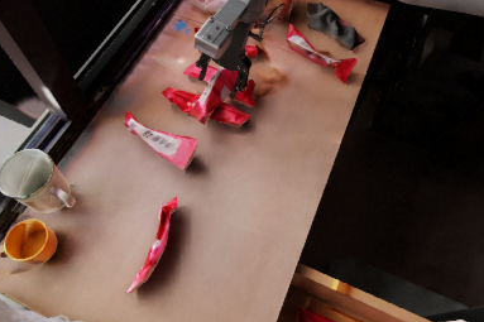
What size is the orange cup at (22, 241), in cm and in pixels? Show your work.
Real size: about 7.7 cm
Edge pixels: (8, 231), (47, 259)
Size in pixels = sqrt((47 - 8)^2 + (259 - 231)^2) = 48 px
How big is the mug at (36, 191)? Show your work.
Real size: about 11.7 cm
Edge pixels: (12, 154), (51, 213)
Size in pixels = sqrt((51 - 12)^2 + (213 - 154)^2) = 71 px
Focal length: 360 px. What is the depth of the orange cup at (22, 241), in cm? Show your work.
Depth = focal length * real size / size in pixels = 360 * 7.7 / 48 = 57.8 cm
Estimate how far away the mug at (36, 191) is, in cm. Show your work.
Depth = focal length * real size / size in pixels = 360 * 11.7 / 71 = 59.3 cm
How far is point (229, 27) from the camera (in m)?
0.518
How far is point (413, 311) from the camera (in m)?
1.186
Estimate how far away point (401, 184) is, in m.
1.674
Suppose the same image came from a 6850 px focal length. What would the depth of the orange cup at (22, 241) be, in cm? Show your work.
Depth = focal length * real size / size in pixels = 6850 * 7.7 / 48 = 1098.9 cm
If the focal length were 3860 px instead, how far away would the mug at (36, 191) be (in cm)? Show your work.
Depth = focal length * real size / size in pixels = 3860 * 11.7 / 71 = 636.1 cm
